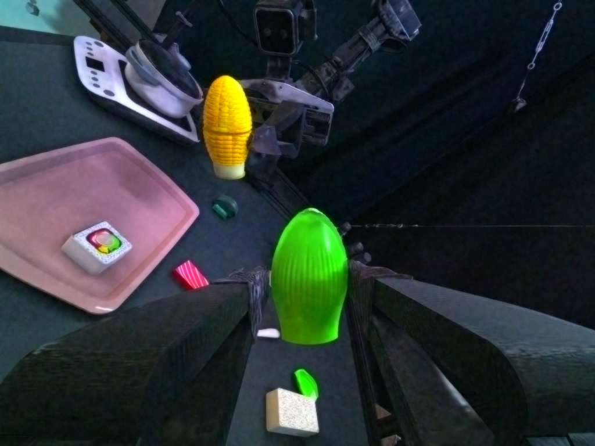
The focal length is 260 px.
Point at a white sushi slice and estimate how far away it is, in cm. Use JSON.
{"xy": [99, 251], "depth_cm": 23.3}
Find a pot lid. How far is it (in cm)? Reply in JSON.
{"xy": [165, 66], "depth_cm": 40.6}
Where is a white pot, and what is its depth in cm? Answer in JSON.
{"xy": [140, 74], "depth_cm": 38.6}
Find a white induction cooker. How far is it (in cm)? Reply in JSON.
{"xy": [95, 56], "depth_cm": 39.2}
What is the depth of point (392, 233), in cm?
75.8
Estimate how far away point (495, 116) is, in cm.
74.8
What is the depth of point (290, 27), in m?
0.267
